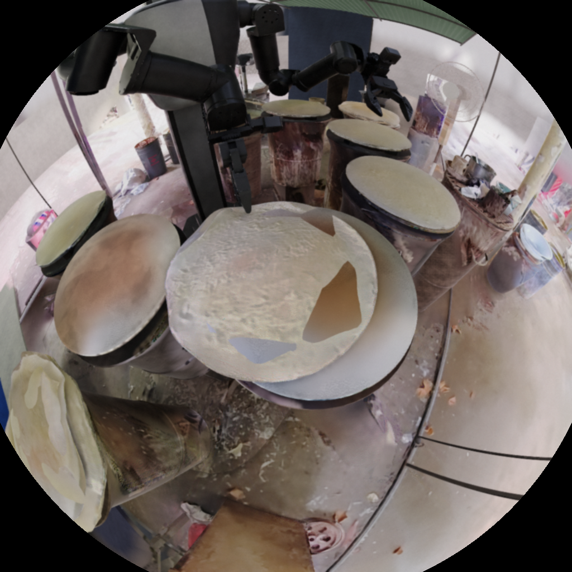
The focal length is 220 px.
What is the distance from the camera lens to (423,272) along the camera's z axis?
2.991 ft

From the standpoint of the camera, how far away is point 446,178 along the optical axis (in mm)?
616

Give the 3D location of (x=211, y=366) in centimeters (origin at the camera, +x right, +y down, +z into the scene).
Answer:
(-10.9, 11.7, 29.1)

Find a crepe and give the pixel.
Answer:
(277,301)

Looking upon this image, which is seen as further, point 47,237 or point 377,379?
point 47,237

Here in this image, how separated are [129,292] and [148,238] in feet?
0.486

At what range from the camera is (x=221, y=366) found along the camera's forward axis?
0.959 ft

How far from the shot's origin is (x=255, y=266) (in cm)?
37.5

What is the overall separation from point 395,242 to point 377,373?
381 millimetres

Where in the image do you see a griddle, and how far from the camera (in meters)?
[368, 357], 0.304 meters

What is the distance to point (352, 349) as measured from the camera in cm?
31.0

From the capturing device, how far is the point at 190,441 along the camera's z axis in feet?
2.139

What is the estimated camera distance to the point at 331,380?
0.948 ft

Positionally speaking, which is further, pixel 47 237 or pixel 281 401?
pixel 47 237

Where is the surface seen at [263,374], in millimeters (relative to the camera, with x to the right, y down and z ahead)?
(-31, 125, 291)

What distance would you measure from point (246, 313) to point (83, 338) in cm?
35.2

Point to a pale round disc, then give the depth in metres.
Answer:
[379, 133], 0.756 metres

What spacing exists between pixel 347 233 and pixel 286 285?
179 millimetres

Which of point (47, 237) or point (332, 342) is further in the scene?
point (47, 237)

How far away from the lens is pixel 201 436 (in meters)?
0.765

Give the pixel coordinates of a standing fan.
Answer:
(454,109)
